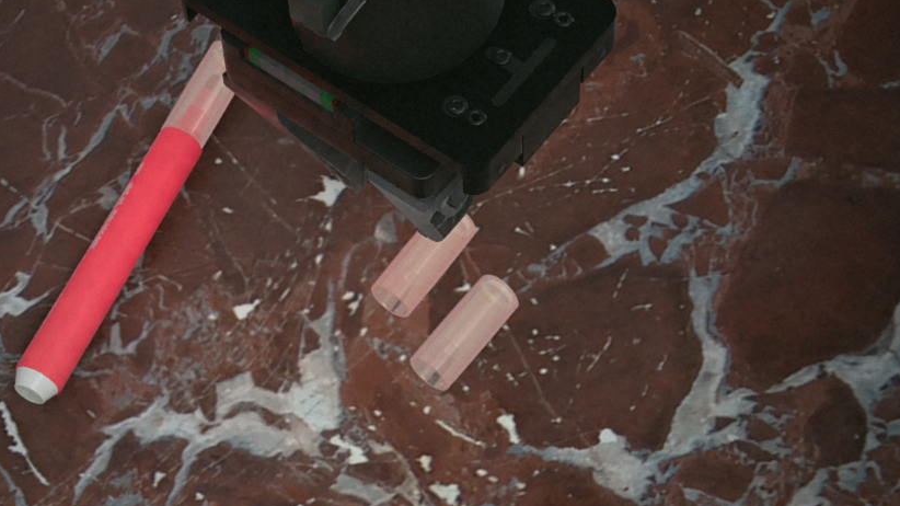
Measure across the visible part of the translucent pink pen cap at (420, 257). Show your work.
True span ≈ 1.4 cm
Edge pixels: (406, 245), (442, 275)
Span in the image = √((442 − 406)² + (275 − 245)²) = 47 px
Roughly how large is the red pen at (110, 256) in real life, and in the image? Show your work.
True span ≈ 9.8 cm
Edge pixels: (26, 399), (184, 131)
Span in the image = √((184 − 26)² + (399 − 131)²) = 311 px
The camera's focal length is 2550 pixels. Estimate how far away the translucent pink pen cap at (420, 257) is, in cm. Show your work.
Distance = focal length × true span ÷ span in the image = 2550 × 1.4 ÷ 47 = 76.0 cm
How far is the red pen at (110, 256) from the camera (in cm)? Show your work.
Distance = focal length × true span ÷ span in the image = 2550 × 9.8 ÷ 311 = 80.4 cm
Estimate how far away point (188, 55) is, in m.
0.829
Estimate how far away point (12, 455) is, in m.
0.759
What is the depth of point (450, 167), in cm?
64.7
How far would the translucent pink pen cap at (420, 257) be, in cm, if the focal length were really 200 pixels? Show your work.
Distance = focal length × true span ÷ span in the image = 200 × 1.4 ÷ 47 = 6.0 cm
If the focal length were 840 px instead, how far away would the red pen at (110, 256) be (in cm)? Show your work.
Distance = focal length × true span ÷ span in the image = 840 × 9.8 ÷ 311 = 26.5 cm
